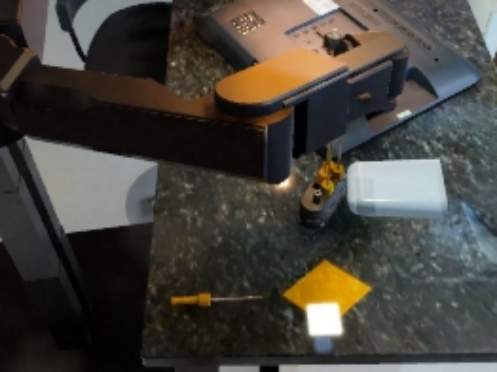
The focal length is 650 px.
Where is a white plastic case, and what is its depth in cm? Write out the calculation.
Pixel: (412, 196)
Endpoints: (347, 189), (445, 189)
Size in pixels = 445 - 347 = 98 px
True size ≈ 14.2 cm
Depth = focal length * true size / size in pixels = 650 * 14.2 / 98 = 94.2 cm
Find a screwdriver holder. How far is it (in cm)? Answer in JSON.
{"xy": [310, 219], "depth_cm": 96.6}
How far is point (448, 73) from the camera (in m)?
1.135
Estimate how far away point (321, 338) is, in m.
0.860
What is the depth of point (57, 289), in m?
1.474
